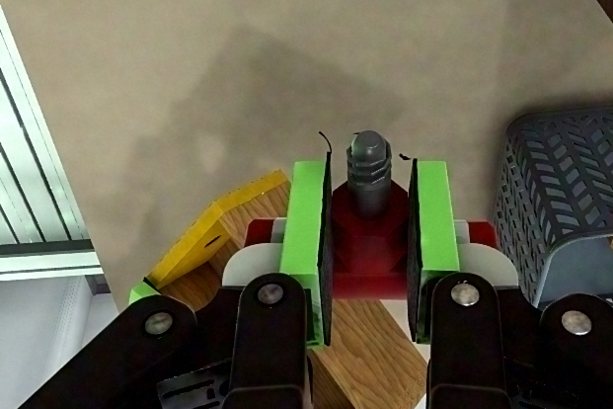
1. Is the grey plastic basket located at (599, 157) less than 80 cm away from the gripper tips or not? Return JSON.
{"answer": true}
